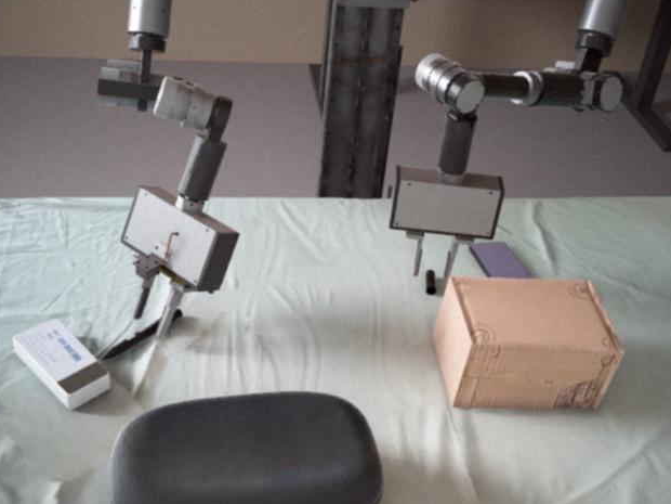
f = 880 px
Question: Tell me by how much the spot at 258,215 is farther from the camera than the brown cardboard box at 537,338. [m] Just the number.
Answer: 0.36

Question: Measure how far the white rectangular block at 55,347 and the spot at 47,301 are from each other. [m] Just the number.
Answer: 0.13

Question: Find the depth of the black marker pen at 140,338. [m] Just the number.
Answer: 1.20

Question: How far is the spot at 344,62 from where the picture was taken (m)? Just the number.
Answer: 1.82

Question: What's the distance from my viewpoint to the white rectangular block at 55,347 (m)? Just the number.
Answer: 1.15

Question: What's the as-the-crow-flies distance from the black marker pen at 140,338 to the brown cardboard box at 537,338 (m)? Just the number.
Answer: 0.53

